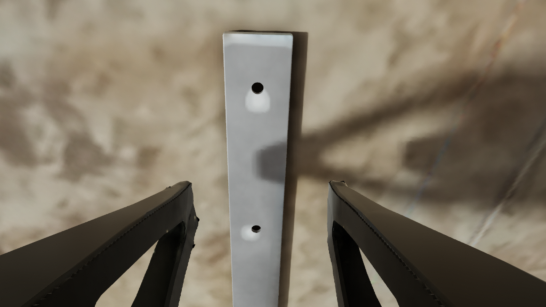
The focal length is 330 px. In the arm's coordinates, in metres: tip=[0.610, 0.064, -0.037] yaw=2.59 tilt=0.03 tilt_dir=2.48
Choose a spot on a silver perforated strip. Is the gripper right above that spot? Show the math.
Silver perforated strip: pixel (264, 170)
Going straight down, the gripper lands at: (261, 167)
Offset right in the picture ≈ 0.002 m
Offset up in the picture ≈ -0.001 m
Picture right, in the arm's axes = (cos(yaw), sin(yaw)) = (cos(2.59), sin(2.59)) = (-0.852, 0.524)
Picture up, in the arm's axes = (-sin(yaw), cos(yaw)) = (-0.524, -0.852)
Move = offset right × picture right + offset up × picture up = 0.002 × (-0.852, 0.524) + (-0.001) × (-0.524, -0.852) = (-0.001, 0.002) m
New position = tip + move = (0.610, 0.064) + (-0.001, 0.002) = (0.609, 0.066) m
Length of the move = √((-0.001)² + 0.002²) = 0.002 m
Lined up (within 0.02 m)? 0.002 < 0.02, so yes
